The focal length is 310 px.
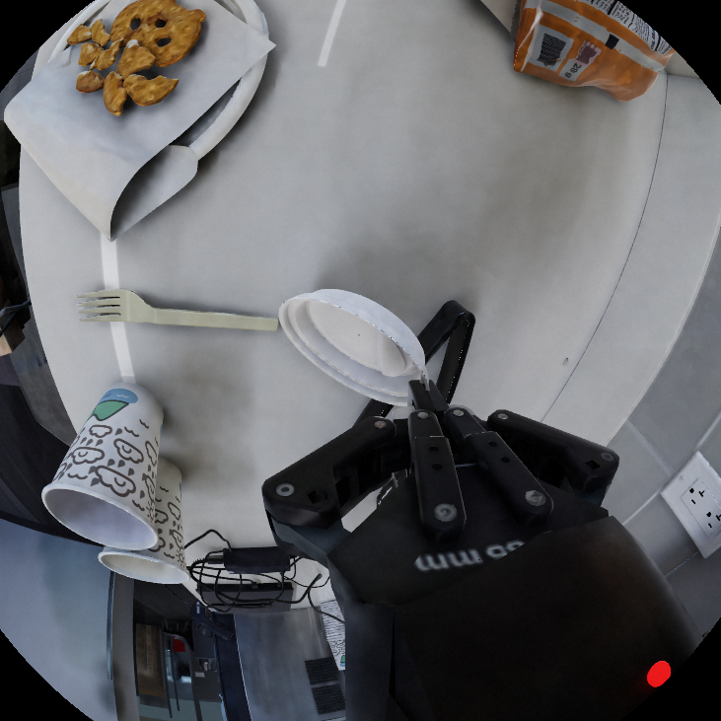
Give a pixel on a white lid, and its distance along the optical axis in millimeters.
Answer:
[351, 344], 190 millimeters

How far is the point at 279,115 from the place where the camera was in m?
0.133

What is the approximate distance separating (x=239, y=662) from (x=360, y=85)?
123.3 centimetres

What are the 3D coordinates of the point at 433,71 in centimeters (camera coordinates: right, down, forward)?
(4.8, -18.6, 13.1)

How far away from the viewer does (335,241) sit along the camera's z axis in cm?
18.9

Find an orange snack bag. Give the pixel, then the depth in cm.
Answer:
(527,63), 12.3 cm

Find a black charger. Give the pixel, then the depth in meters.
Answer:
[254, 558], 0.394 meters

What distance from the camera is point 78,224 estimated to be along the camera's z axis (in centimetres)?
12.6

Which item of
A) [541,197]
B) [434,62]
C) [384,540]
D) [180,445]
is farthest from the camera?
[180,445]

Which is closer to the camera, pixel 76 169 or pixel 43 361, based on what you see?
pixel 76 169

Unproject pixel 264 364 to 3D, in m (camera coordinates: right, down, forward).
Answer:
(-0.073, 0.003, 0.228)

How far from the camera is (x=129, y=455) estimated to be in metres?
0.154

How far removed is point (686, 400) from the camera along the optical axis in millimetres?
202

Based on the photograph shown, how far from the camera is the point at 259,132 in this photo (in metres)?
0.136

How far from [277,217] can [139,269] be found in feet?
0.325

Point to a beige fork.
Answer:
(134, 308)

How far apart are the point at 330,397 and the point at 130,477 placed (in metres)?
0.173

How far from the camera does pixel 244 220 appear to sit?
16.5 centimetres

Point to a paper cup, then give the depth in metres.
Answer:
(113, 468), 0.137 metres

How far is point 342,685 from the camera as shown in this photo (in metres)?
0.567

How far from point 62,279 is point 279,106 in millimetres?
188
